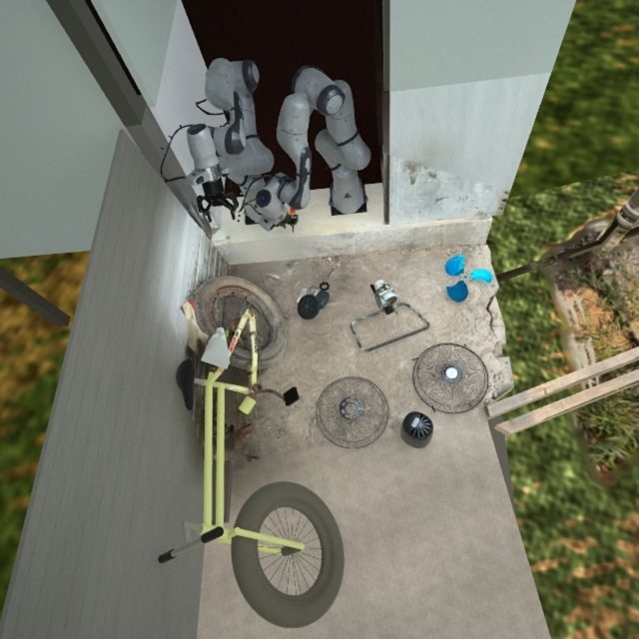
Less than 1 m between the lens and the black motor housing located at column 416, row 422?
Nope

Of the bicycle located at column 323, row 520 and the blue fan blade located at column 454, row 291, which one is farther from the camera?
The blue fan blade

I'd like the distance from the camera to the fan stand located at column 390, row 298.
1.92 m

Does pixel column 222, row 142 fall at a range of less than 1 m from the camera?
Nope

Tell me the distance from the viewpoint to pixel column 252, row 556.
1.50 m

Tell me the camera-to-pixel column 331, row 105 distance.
1.60 m

